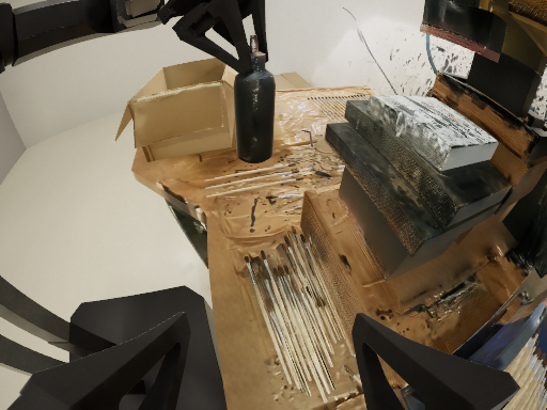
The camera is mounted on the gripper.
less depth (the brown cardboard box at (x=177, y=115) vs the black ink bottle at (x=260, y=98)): the black ink bottle
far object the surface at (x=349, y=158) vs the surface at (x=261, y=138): the surface at (x=261, y=138)
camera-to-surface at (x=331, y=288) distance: 28 cm
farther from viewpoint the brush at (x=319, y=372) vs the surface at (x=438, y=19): the brush at (x=319, y=372)
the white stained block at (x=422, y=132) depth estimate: 14 cm
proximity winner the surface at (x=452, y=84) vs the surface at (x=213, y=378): the surface at (x=452, y=84)
